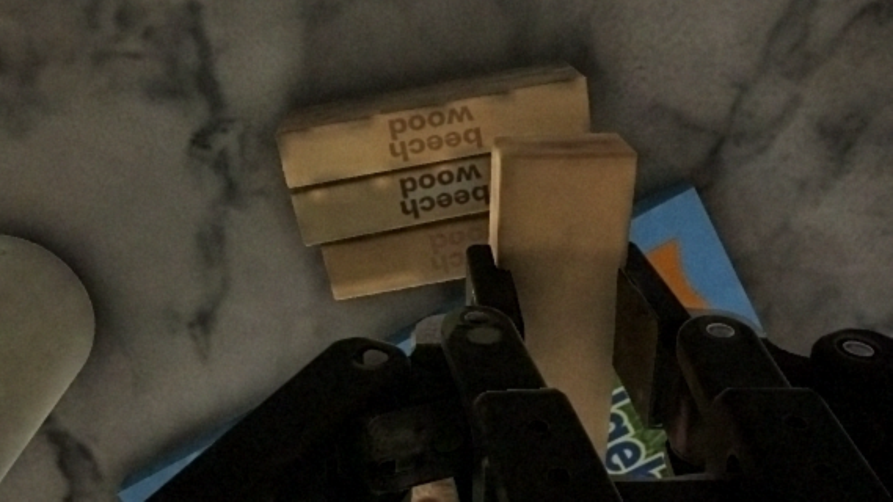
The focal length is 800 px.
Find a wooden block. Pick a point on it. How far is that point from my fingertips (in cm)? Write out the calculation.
Where the fingertips would meet: pixel (547, 285), depth ≈ 17.0 cm
Wooden block: pixel (422, 137), depth ≈ 19.1 cm
Ahead = object depth - fingertip depth = 19.1 - 17.0 = 2.1 cm
Right of the fingertips ≈ -2.6 cm
Down from the fingertips ≈ -3.4 cm
Straight-line distance = √(ahead² + right² + down²) = √(2.1² + (-2.6)² + (-3.4)²) = 4.8 cm
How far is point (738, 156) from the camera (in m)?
0.220
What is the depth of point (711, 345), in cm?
12.0
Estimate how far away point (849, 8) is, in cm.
20.7
